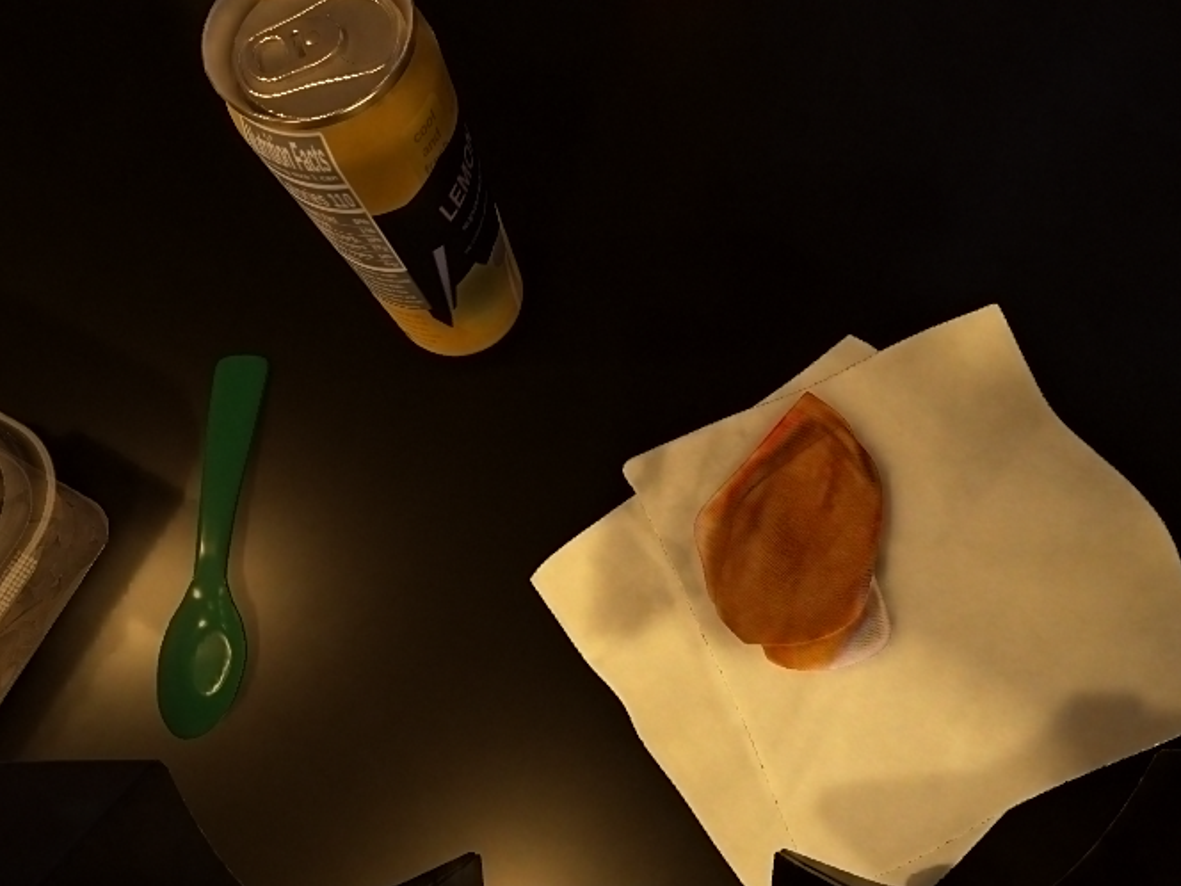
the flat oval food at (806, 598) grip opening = 3 in
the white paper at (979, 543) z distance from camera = 10 in
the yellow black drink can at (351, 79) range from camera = 6 in
